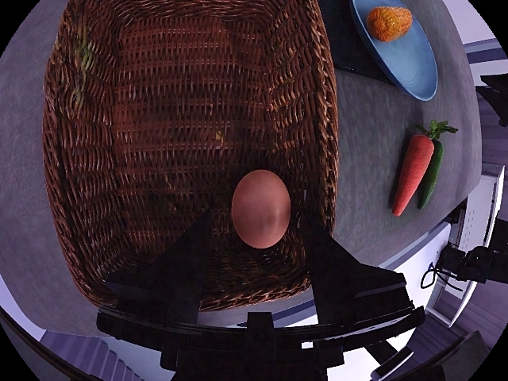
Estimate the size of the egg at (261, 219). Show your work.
Actual size ≈ 5.6 cm
Edge pixels: (261, 169), (261, 248)
Size in pixels = 248 - 169 = 79 px
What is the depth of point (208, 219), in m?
0.13
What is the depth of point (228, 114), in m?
0.15
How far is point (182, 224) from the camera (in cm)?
15.9
